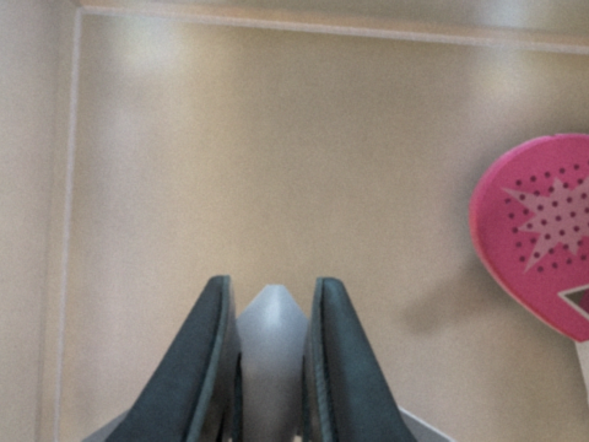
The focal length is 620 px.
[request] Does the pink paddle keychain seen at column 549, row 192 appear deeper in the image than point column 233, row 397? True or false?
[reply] true
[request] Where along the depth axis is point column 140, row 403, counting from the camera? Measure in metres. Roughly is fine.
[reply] 0.07 metres
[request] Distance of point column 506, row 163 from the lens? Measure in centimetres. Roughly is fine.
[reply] 15 centimetres
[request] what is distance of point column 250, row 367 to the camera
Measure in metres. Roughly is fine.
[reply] 0.10 metres
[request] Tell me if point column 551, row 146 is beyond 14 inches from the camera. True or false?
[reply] false
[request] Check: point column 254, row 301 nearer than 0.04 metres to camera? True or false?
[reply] false
